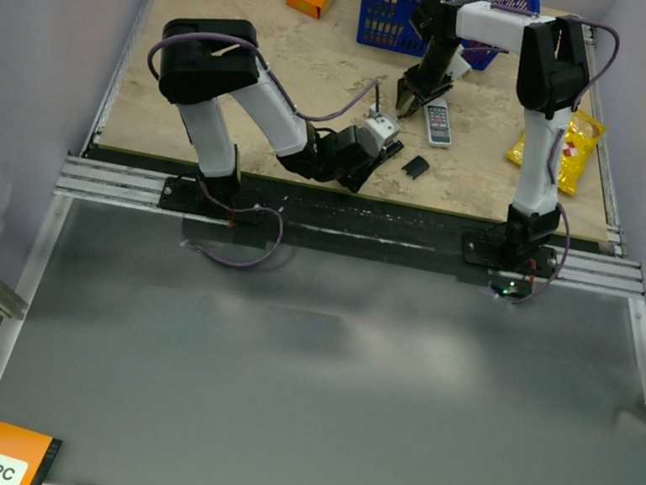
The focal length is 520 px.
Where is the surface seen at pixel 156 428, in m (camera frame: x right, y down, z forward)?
(-0.268, 0.298, 0.831)

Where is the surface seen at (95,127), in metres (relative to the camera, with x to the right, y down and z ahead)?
(-0.491, -0.248, 1.118)

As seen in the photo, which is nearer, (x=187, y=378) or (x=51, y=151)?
(x=187, y=378)

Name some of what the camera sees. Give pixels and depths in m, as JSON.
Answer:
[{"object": "white remote control", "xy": [436, 110], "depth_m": 1.188}, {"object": "blue shopping basket", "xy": [403, 6], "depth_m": 1.133}]

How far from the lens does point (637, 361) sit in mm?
1006

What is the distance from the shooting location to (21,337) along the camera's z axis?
0.860 m

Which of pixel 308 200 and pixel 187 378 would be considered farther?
pixel 308 200

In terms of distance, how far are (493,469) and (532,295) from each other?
0.322m

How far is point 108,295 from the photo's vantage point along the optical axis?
911mm

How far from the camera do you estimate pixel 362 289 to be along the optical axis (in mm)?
987

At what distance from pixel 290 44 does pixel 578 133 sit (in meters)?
0.703

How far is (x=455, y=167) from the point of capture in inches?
45.27

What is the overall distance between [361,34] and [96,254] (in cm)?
77.6

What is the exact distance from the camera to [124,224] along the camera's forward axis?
0.972m

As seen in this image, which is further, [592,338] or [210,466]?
[592,338]

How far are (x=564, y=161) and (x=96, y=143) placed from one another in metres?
1.009

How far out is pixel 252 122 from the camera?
1.120 metres

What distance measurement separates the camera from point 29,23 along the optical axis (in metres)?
0.800
